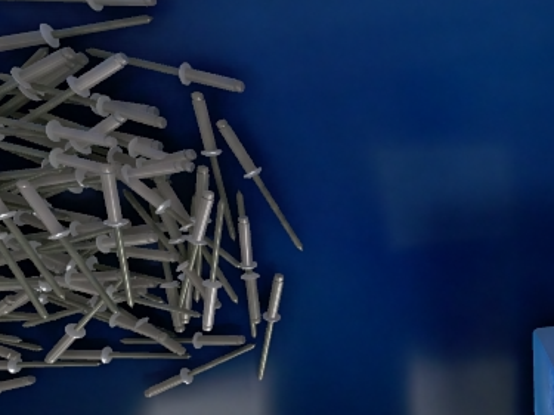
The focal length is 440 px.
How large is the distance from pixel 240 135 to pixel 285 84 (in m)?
0.022

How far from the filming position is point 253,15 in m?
0.153

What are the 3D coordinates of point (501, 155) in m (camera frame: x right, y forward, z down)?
(0.074, 0.134, -0.018)

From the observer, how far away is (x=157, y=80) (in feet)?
0.544

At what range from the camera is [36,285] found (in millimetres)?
183

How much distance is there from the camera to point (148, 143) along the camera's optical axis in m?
0.163

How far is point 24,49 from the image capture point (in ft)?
0.580

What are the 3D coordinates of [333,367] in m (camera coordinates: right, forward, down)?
(0.023, 0.167, 0.062)

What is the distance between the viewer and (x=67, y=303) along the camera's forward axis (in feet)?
0.603

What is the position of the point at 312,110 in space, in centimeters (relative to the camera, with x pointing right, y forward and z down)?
(1.5, 15.2, -2.9)

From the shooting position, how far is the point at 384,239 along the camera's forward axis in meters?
0.151

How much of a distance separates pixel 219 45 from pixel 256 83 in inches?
0.55

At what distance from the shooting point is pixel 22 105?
17.7cm

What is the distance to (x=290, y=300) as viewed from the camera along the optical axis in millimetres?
167
